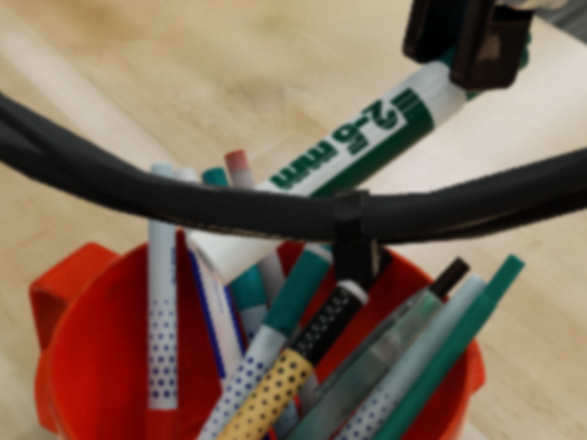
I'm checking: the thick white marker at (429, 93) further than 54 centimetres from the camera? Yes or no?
No.
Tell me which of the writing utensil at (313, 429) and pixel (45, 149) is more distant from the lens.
The writing utensil at (313, 429).
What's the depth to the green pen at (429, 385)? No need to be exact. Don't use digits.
Thirty-eight centimetres.
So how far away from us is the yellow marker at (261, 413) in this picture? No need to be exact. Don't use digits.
Forty centimetres.
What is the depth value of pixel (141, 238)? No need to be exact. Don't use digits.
Fifty-six centimetres.
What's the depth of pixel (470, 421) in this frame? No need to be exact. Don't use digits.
Forty-seven centimetres.
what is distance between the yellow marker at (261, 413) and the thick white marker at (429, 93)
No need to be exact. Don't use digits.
Thirteen centimetres.
